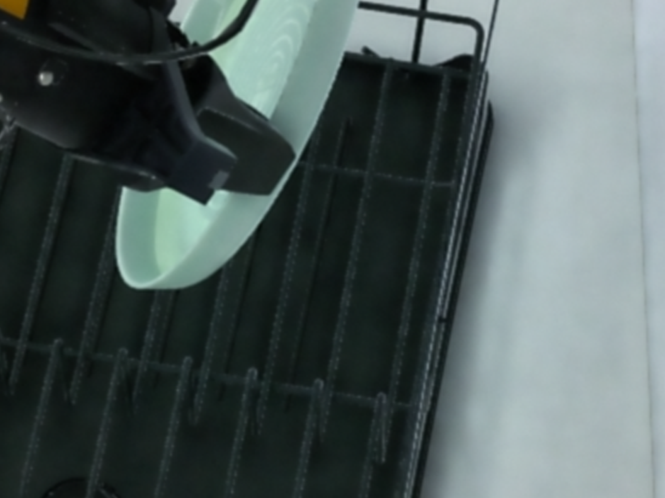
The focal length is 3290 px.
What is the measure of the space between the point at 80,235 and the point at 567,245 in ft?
0.755

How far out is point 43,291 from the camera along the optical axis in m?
1.527

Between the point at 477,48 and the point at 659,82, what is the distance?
0.085 meters

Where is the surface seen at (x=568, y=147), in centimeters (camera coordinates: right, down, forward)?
(11.4, -4.9, 159.0)

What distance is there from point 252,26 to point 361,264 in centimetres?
21.9

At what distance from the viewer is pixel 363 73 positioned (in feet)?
5.226

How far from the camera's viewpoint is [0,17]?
43.18 inches

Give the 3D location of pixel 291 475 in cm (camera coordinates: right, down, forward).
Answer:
(-1.8, 10.2, 148.5)

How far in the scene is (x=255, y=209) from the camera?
122.8cm

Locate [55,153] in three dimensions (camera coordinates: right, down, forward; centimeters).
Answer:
(-13.2, -4.5, 156.7)

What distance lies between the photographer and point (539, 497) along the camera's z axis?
4.902 ft

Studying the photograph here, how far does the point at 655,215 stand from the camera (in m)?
1.514

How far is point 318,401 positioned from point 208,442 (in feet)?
0.299

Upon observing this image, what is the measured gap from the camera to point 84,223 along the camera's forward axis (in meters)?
1.548

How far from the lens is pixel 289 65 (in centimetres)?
128.1

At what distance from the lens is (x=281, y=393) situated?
1.505 m

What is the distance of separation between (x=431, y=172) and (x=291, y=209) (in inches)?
2.73
